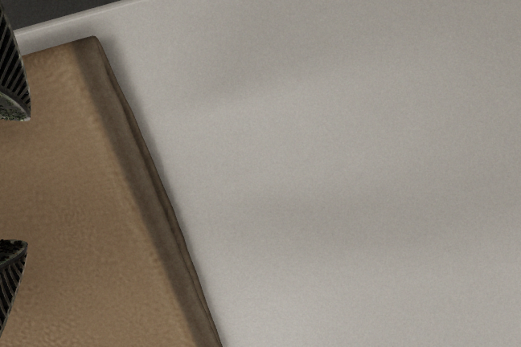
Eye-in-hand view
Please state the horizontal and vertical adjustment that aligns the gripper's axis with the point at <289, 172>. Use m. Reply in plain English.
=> Pointing the fingers straight at the point at <289, 172> calls for a shift of 0.088 m to the right and 0.003 m up.
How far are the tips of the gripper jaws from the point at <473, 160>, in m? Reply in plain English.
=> From the end effector fingertips to the point at <473, 160> it is 0.160 m.
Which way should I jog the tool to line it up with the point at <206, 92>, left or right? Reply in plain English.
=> The lateral correction needed for the point at <206, 92> is to the right.
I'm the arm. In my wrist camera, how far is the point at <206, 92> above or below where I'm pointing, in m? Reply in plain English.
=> From the hand camera's perspective, the point at <206, 92> is offset from the gripper centerline by 0.034 m up.
